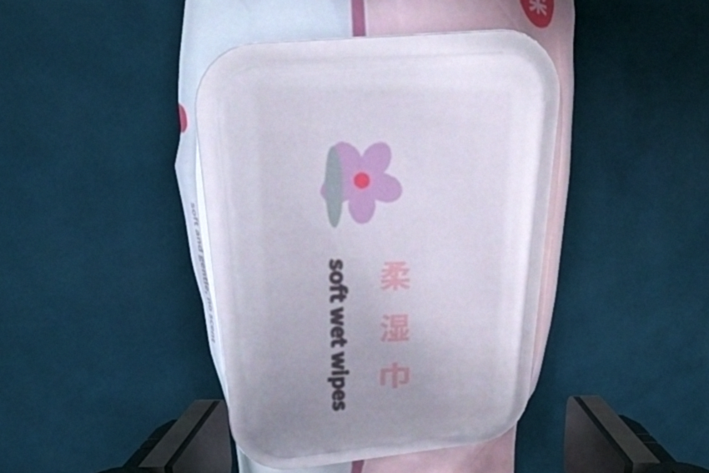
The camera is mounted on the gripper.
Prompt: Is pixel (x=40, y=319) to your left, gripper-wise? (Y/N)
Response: Y

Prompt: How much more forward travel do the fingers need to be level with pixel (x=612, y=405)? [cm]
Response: That'd be 5.5 centimetres.

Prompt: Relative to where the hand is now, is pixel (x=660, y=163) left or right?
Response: Looks like right.

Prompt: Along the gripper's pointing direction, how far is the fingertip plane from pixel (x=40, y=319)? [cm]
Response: 1.8 centimetres along the approach axis.

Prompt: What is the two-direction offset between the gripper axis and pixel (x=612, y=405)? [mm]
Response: Move the gripper 78 millimetres right and 18 millimetres down.

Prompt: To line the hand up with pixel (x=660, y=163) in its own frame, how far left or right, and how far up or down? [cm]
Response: Move 8.4 centimetres right and 6.6 centimetres up.

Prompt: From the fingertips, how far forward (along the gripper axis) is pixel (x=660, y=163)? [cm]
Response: That'd be 5.2 centimetres.

